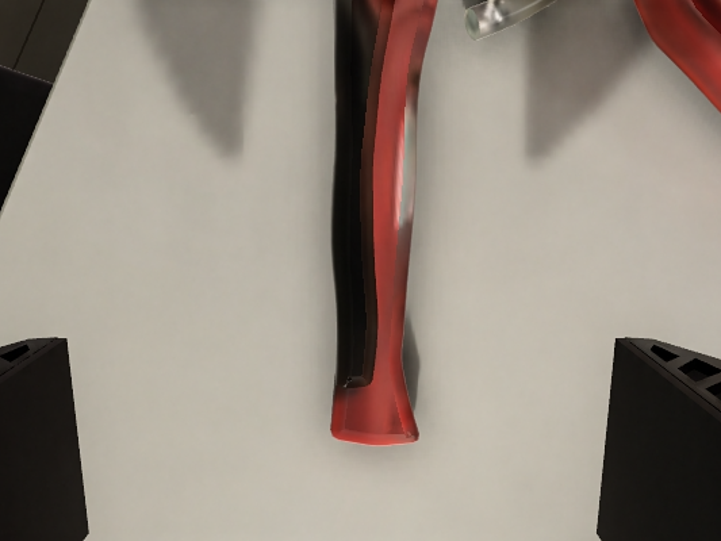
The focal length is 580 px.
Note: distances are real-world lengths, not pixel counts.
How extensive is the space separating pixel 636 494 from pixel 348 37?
9.6cm

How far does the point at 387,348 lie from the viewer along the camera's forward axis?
0.120m

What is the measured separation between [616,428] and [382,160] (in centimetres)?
6.9

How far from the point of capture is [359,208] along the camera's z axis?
0.119 meters

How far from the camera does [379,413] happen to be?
0.120 metres

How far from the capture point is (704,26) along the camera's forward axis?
12.1cm

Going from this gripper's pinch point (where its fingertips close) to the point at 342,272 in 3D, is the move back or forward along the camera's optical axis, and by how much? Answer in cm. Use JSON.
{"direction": "forward", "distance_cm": 3.9}

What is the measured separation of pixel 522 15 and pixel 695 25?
1.39 inches

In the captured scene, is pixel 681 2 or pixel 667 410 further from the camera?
pixel 681 2

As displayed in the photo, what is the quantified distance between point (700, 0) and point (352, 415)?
11.2 cm

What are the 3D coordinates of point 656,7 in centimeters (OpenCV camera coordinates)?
(6.4, -5.7, 12.7)

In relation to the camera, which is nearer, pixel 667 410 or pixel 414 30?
pixel 667 410

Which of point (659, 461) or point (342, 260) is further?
point (342, 260)

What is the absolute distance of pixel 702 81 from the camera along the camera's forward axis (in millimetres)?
129

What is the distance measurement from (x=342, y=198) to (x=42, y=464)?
0.236ft

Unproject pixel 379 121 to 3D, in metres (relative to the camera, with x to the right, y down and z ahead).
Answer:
(0.004, -0.031, 0.120)

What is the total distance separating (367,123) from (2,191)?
539 mm

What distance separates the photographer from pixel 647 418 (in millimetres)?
63

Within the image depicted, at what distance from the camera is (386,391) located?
0.120m

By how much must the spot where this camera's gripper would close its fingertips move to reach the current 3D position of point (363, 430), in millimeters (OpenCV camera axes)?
(3, 13, 40)

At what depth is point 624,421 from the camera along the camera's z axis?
0.069 m

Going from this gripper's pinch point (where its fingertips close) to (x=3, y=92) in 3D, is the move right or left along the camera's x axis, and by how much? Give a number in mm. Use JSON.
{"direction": "left", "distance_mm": 331}

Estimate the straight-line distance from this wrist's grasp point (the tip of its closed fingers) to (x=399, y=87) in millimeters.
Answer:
71

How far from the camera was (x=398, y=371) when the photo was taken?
0.121 m

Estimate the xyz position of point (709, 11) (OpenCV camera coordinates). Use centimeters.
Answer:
(7.2, -5.4, 12.1)
